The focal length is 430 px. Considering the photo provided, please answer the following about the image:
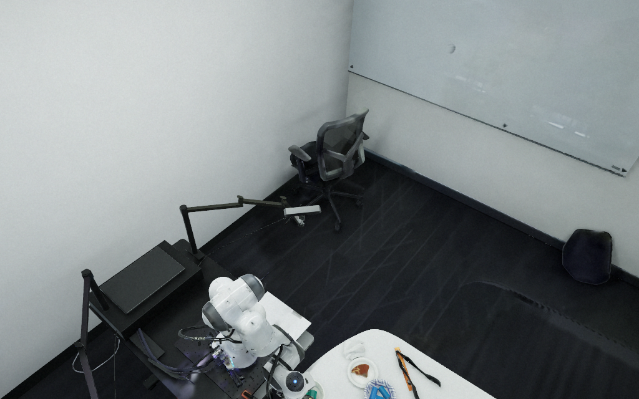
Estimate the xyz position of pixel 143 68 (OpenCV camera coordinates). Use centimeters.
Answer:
(-96.8, -72.1, 233.8)

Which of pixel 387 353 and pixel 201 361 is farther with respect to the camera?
pixel 387 353

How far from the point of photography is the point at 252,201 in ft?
7.228

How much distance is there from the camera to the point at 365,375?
2.084 meters

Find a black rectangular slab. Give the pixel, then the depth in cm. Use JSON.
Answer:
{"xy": [158, 270], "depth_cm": 221.6}

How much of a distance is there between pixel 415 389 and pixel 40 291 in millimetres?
2142

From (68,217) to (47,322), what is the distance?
72.1 cm

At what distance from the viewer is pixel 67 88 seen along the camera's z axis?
2.064 meters

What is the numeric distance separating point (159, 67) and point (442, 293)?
2.572 metres

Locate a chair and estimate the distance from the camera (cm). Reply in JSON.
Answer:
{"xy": [308, 159], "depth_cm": 335.5}

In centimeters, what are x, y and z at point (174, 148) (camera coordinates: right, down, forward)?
(-94.6, -33.6, 277.8)

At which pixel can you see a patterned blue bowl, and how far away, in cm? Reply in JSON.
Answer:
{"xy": [387, 386], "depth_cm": 203.7}

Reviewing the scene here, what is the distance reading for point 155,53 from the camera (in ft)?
7.735

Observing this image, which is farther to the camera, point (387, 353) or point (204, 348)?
point (387, 353)

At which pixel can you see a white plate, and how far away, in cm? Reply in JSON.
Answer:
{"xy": [360, 383], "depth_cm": 206.8}

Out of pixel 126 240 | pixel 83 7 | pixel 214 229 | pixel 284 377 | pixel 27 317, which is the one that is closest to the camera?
pixel 284 377

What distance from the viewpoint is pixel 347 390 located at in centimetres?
204.3

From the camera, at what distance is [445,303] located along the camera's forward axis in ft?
10.792

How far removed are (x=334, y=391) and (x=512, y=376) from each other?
1526 mm

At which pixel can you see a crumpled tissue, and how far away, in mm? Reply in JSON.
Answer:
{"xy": [359, 345], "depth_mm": 2159}

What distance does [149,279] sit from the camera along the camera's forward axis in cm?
217.3

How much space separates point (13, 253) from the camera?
2223 mm
